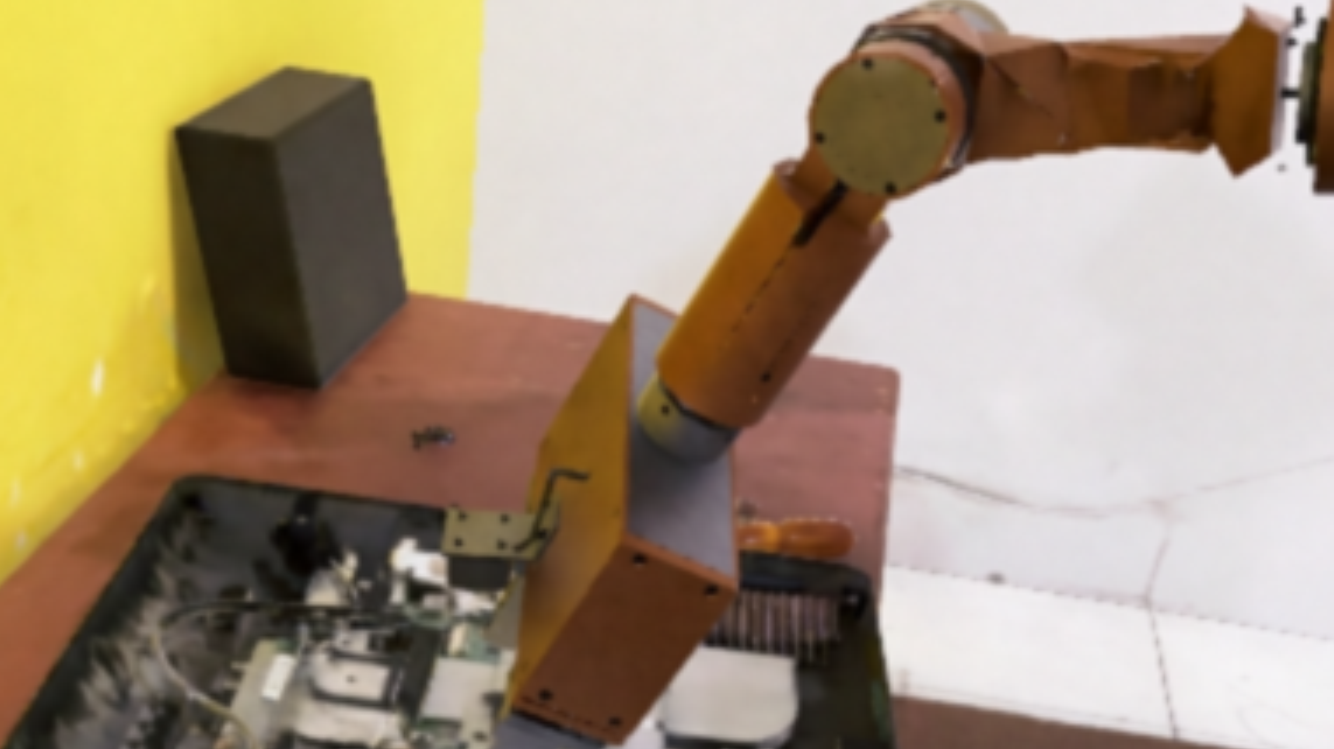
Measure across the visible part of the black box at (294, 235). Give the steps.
True size ≈ 21.7 cm
Opposite edges: (268, 77), (320, 388)
Apparent size = √((320 - 268)² + (388 - 77)²) = 315 px
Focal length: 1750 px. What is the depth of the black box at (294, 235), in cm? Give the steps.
Depth = focal length · true size / apparent size = 1750 · 21.7 / 315 = 120.6 cm
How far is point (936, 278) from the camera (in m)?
1.861
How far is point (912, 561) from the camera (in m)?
2.025
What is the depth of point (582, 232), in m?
1.907
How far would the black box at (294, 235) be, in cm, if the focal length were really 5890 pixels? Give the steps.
Depth = focal length · true size / apparent size = 5890 · 21.7 / 315 = 405.8 cm
